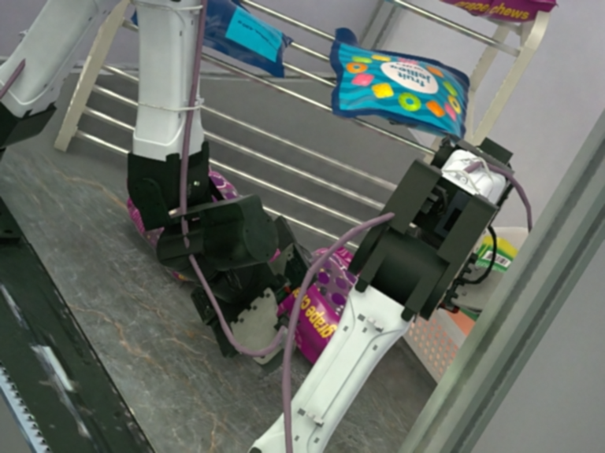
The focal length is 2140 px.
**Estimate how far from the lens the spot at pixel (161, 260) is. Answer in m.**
About 2.22 m.

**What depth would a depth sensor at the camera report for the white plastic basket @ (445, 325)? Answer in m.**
About 2.41 m.

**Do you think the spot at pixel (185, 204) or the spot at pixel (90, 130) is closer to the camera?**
The spot at pixel (185, 204).

